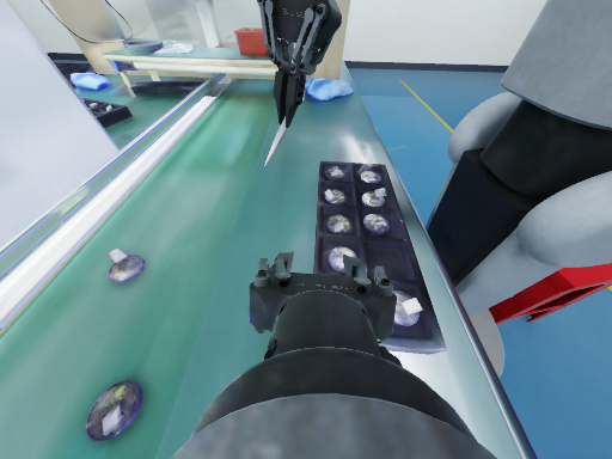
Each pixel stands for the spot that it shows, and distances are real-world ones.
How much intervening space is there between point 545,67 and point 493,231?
0.20m

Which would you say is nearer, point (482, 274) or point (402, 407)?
point (402, 407)

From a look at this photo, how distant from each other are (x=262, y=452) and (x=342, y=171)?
16.70 inches

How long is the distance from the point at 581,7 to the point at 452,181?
241mm

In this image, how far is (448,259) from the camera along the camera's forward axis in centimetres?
42.9

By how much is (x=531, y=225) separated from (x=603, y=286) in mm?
894

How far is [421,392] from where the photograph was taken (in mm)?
37

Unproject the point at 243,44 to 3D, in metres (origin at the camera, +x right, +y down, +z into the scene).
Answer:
(-0.209, -0.616, 0.635)

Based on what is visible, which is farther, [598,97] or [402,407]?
[598,97]

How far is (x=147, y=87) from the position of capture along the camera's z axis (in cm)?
70.6

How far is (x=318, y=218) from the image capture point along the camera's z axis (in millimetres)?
310

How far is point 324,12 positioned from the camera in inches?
6.97

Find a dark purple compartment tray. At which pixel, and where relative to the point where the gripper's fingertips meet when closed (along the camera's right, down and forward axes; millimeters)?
(369,246), offset (85, -4, 60)

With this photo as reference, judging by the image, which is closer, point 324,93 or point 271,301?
point 271,301

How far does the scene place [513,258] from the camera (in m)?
0.30

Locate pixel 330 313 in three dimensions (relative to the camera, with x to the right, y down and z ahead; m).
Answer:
(0.010, 0.033, 0.074)

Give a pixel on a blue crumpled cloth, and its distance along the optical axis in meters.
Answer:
(332, 89), 0.722 meters

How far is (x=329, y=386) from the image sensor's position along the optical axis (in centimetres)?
3.4

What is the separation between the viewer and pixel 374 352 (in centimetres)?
6.3
